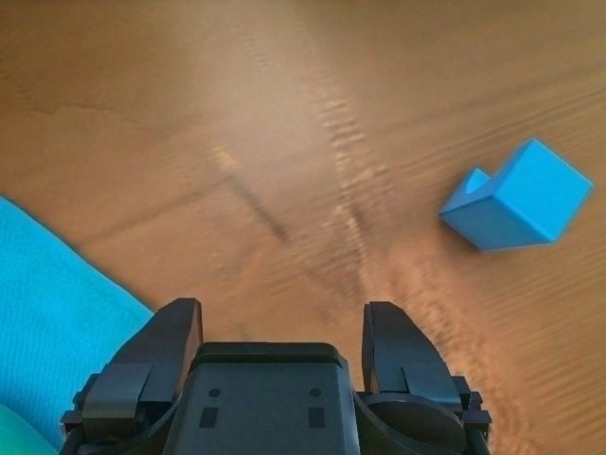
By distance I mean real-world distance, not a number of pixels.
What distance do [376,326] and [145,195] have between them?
0.478 ft

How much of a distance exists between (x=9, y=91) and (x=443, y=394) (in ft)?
0.778

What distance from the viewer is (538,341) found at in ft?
0.816

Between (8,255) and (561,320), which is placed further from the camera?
(561,320)

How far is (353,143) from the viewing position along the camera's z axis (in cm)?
25.1

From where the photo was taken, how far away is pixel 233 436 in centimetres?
7.1

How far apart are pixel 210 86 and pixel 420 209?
12.1 cm

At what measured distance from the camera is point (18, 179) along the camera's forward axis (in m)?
0.235

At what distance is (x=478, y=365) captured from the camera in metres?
0.245

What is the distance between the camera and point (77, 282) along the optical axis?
229 millimetres

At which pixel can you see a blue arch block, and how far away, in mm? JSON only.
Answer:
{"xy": [550, 191], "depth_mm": 192}

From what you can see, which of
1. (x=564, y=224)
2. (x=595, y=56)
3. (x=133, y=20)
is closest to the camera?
(x=564, y=224)

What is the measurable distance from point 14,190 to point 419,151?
0.197m

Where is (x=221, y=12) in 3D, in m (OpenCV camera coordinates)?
(-0.041, -0.109, 0.252)

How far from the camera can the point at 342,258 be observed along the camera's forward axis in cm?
24.4

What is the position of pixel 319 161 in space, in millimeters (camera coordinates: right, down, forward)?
(8, -33, 248)

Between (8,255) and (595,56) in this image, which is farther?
(595,56)

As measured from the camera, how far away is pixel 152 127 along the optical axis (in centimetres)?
24.3
